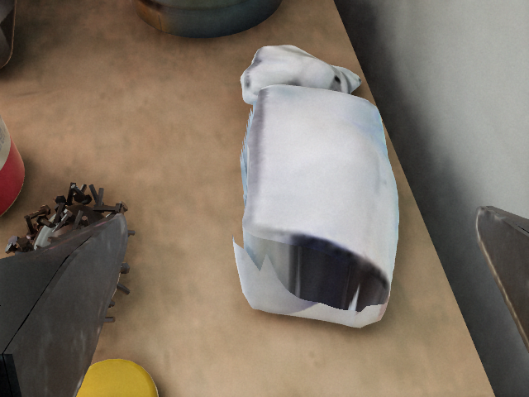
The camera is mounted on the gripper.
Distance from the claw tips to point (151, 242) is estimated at 5.6 inches.
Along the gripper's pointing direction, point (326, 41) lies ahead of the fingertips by 9.1 inches.
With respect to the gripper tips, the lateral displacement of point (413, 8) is 2.6 inches right.
